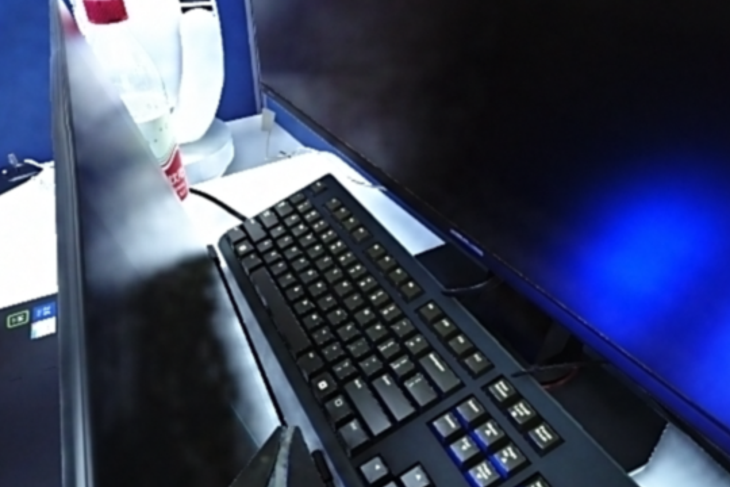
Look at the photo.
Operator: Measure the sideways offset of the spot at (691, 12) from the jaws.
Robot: 0.127 m right
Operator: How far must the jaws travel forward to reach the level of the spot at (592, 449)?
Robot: About 0.136 m
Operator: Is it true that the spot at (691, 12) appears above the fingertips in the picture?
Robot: Yes
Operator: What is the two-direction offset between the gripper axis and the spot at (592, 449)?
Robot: 0.170 m right; 0.122 m down
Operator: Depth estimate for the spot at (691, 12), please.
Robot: About 0.151 m
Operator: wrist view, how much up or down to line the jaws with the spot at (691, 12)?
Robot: 0.098 m up
